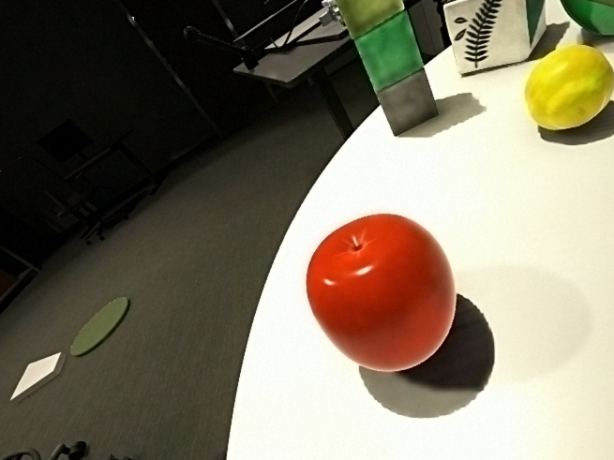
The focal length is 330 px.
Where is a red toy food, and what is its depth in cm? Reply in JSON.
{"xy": [400, 267], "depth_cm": 13.9}
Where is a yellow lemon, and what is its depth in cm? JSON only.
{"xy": [572, 69], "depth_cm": 21.8}
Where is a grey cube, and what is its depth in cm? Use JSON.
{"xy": [399, 109], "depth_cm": 36.4}
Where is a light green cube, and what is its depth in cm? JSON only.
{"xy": [369, 4], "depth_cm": 30.3}
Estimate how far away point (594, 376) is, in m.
0.140
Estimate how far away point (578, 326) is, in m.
0.156
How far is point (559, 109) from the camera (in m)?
0.228
